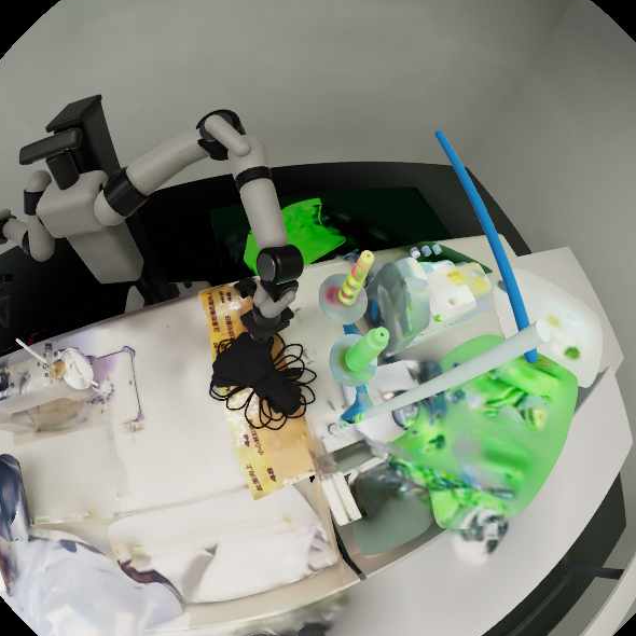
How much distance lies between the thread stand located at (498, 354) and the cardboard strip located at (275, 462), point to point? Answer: 59.2cm
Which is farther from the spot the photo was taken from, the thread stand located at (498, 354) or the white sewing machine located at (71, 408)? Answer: the white sewing machine
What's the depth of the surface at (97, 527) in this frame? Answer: 54.4cm
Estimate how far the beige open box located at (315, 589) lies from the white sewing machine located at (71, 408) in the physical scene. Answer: 80.9cm
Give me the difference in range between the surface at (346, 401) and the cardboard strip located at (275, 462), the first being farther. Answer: 10.5cm
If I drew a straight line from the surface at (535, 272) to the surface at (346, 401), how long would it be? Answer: 143.7cm
